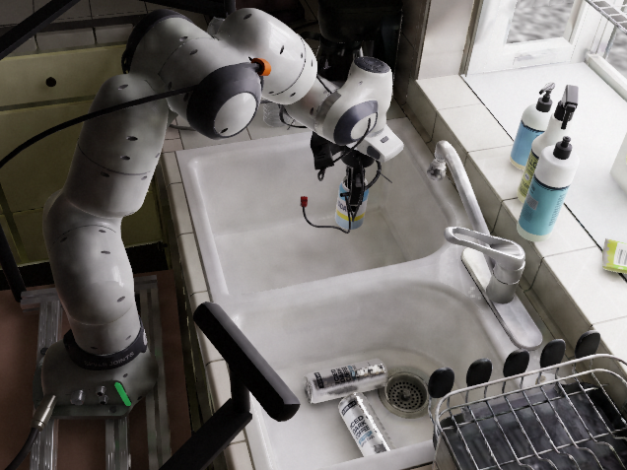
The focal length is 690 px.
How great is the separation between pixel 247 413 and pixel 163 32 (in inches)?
20.16

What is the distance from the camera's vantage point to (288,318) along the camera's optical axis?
4.148 ft

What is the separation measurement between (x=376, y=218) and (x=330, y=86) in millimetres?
546

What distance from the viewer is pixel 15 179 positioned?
2146 millimetres

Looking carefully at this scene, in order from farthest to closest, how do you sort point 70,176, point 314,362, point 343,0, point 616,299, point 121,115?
1. point 343,0
2. point 314,362
3. point 616,299
4. point 70,176
5. point 121,115

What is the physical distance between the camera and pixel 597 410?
1081 mm

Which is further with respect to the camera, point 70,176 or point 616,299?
point 616,299

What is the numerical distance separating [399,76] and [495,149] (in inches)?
14.78

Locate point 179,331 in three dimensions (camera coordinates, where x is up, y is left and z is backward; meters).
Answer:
(-0.200, 0.276, -1.431)

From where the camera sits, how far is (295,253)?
165.3 cm

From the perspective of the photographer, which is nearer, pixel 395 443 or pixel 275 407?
pixel 275 407

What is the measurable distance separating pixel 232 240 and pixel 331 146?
41.8cm

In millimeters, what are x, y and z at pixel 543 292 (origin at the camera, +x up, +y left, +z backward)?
(-102, -411, -1233)

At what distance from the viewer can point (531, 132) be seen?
1.315m

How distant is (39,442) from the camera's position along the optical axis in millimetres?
1206

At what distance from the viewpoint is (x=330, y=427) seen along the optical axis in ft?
4.211

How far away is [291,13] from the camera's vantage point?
1932 mm
